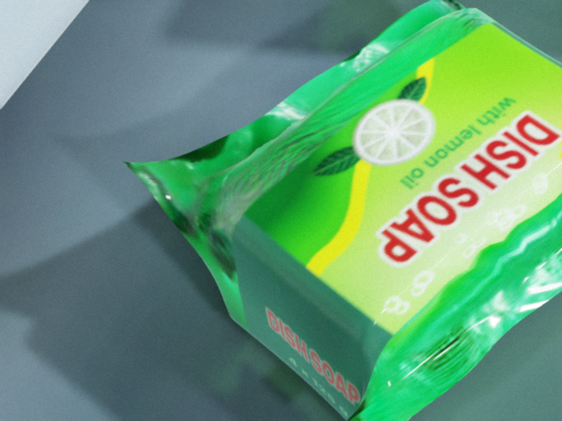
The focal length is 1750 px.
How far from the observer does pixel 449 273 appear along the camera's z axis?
46.0 cm

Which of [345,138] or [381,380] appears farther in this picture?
[345,138]

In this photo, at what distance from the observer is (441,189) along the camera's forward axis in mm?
474

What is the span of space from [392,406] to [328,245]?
0.046 m

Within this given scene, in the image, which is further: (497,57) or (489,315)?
(497,57)

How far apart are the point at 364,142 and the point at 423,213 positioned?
0.094ft

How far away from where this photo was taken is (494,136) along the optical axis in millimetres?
484

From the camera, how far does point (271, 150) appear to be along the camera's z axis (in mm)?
486

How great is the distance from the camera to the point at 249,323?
0.502 meters

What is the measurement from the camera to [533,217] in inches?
18.59

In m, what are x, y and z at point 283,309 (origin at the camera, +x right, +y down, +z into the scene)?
(0.001, 0.027, 0.475)

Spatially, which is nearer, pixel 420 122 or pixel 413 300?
pixel 413 300

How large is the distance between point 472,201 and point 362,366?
0.055m

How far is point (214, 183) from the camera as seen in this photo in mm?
494

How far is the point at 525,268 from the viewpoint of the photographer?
47.2 cm

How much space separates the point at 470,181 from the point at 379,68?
0.047m

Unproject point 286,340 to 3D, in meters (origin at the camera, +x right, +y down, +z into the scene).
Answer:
(0.002, 0.036, 0.487)

